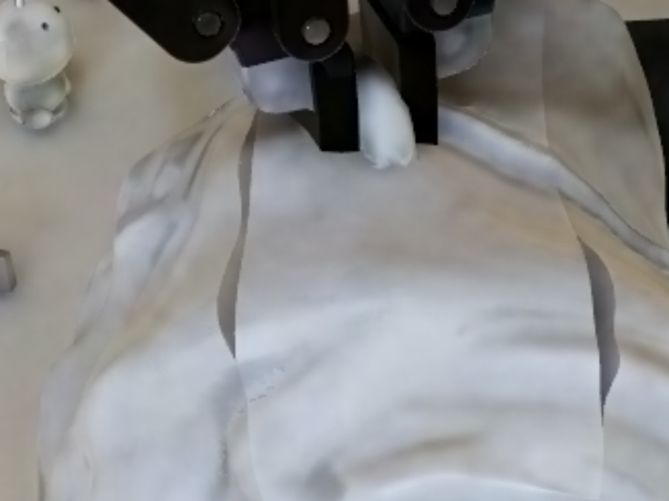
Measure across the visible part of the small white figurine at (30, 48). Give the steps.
Actual size ≈ 6.5 cm
Endpoints: (7, 2), (63, 114)
Size in pixels = √((63 − 7)² + (114 − 2)²) = 125 px
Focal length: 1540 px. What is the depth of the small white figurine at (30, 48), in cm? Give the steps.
Depth = focal length × actual size / size in pixels = 1540 × 6.5 / 125 = 80.1 cm
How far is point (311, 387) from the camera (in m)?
0.24
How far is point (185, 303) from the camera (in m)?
0.26
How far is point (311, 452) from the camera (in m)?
0.24
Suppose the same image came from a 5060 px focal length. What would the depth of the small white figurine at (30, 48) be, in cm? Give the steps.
Depth = focal length × actual size / size in pixels = 5060 × 6.5 / 125 = 263.1 cm
